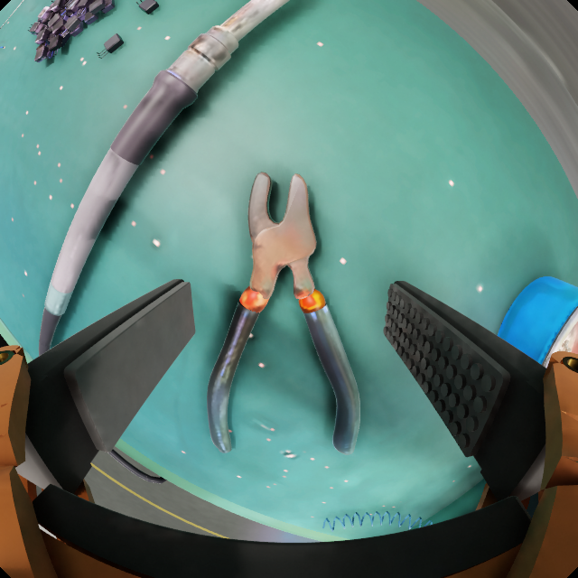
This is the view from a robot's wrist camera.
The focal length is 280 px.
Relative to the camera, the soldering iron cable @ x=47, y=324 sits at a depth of 12.0 cm.
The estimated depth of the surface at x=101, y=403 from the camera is 4.1 cm.
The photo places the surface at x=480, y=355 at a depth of 4.2 cm.
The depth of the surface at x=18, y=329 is 13.8 cm.
